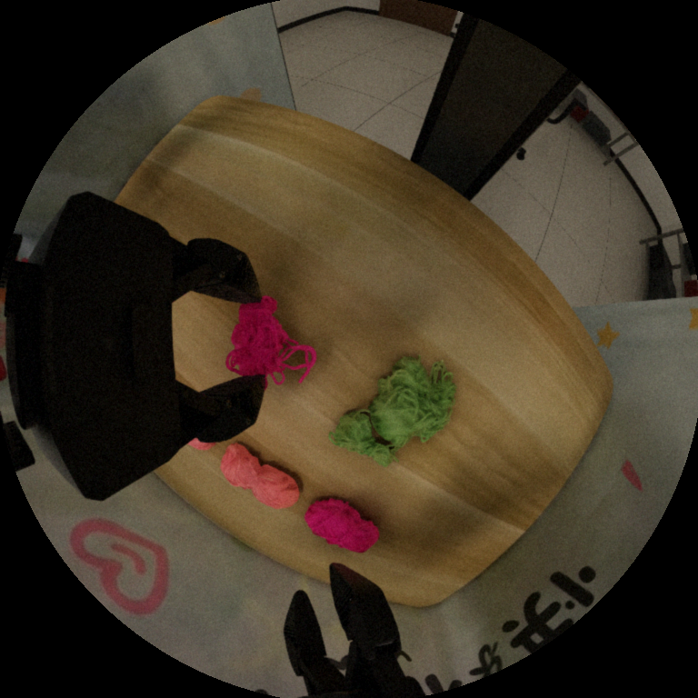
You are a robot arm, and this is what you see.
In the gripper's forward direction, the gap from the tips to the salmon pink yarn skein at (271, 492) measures 24 mm.
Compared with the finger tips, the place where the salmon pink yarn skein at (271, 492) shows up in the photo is lower.
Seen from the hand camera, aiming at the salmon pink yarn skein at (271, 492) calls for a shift down.
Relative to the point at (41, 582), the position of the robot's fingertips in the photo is higher.
